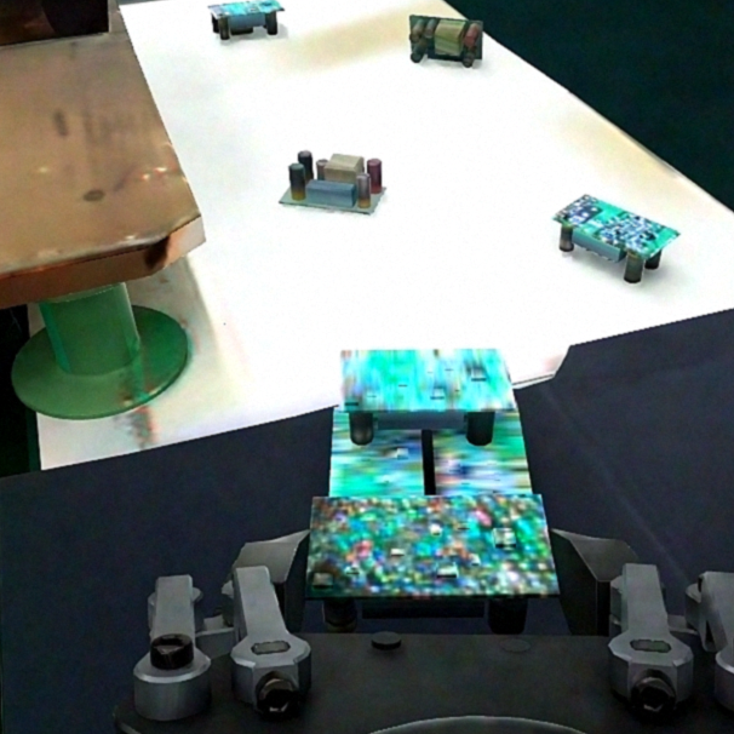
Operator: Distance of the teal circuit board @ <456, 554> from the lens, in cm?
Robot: 21.6 centimetres
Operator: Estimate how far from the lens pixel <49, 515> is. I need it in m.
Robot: 0.331 metres
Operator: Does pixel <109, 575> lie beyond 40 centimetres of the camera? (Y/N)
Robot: N
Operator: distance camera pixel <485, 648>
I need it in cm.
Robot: 13.4 centimetres
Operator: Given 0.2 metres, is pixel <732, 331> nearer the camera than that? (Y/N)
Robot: N
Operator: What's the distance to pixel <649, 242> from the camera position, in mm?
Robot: 459 millimetres
